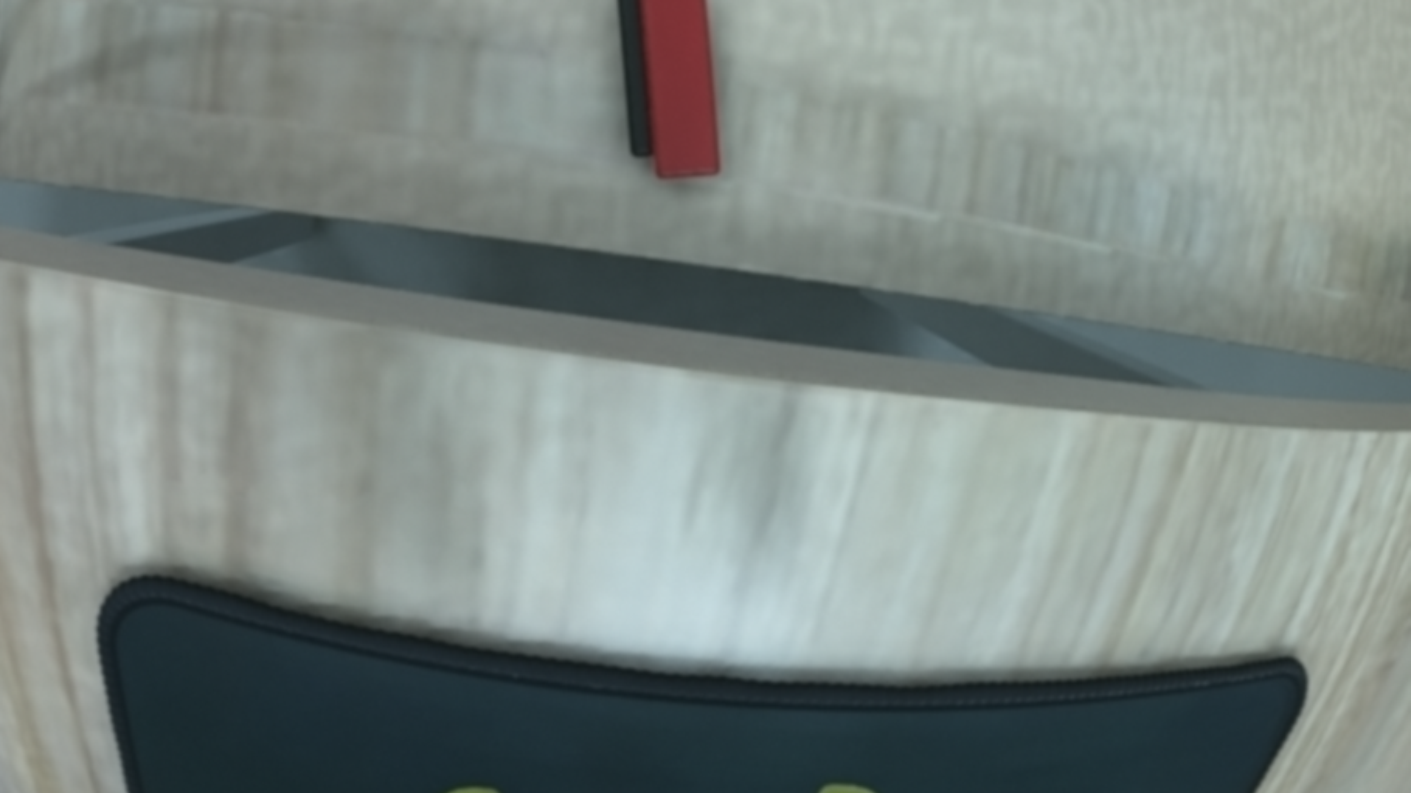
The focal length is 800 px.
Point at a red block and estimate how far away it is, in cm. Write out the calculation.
Pixel: (679, 134)
Opposite edges: (624, 84), (713, 77)
Apparent span = sqrt((713 - 624)**2 + (84 - 77)**2) = 89 px
Actual span ~ 1.5 cm
Depth = focal length * actual span / apparent span = 800 * 1.5 / 89 = 13.5 cm
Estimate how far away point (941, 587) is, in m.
0.107
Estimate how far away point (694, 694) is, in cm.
10.5
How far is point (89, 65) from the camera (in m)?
0.136
